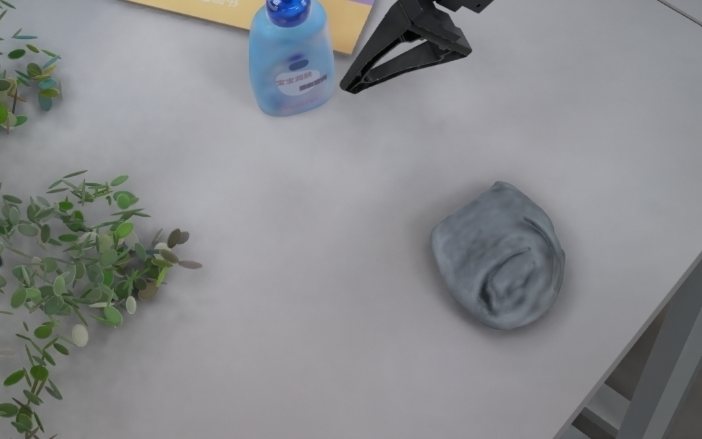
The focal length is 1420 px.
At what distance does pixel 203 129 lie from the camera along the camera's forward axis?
924 millimetres

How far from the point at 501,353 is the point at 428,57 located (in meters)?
0.182

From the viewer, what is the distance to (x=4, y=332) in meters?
0.854

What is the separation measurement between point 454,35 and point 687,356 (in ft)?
1.647

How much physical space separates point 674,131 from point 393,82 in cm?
18.6

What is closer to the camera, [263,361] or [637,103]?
[263,361]

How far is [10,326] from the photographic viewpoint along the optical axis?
33.67 inches

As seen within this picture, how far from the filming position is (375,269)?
34.32 inches

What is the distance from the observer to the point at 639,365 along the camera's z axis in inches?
64.20

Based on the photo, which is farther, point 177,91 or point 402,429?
point 177,91

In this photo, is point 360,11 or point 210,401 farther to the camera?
point 360,11

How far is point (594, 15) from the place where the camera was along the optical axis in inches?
38.08

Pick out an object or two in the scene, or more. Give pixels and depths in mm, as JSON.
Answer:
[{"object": "green potted plant", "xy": [117, 236], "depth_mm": 833}, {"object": "small blue bottle", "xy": [289, 88], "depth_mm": 899}]

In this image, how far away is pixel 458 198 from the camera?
0.896 m

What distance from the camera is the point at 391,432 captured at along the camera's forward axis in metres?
0.819

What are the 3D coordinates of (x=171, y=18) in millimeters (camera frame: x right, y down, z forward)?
(-123, -137, 970)

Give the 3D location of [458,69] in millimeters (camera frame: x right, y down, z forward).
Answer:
(71, -100, 946)

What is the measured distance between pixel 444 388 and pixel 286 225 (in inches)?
5.74
